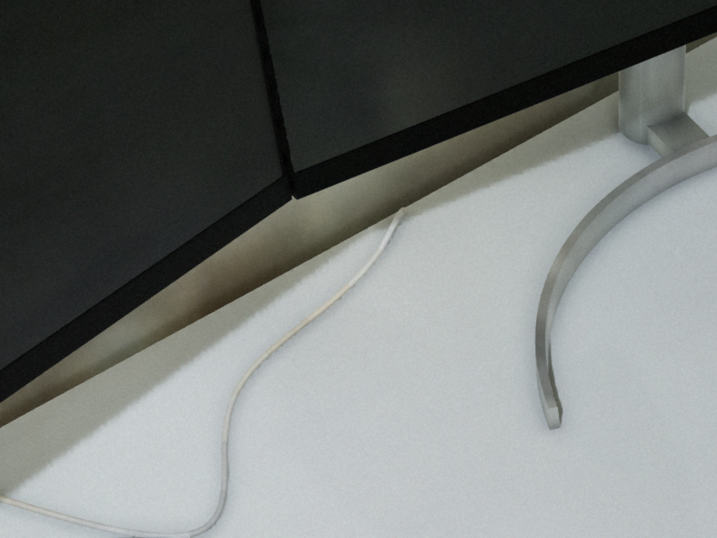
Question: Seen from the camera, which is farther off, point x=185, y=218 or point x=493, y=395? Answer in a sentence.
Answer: It's point x=493, y=395.

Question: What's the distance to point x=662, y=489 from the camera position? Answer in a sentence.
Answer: It's 3.8 ft away.

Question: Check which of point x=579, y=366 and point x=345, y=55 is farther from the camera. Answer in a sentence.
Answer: Point x=579, y=366 is further away.

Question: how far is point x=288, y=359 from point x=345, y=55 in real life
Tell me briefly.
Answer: Approximately 0.9 ft.

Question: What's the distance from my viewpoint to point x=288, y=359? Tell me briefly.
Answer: 4.1 ft, roughly.

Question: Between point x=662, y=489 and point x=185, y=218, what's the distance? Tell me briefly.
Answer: Close to 1.1 ft.

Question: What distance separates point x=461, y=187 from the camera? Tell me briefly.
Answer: Depth: 4.5 ft.

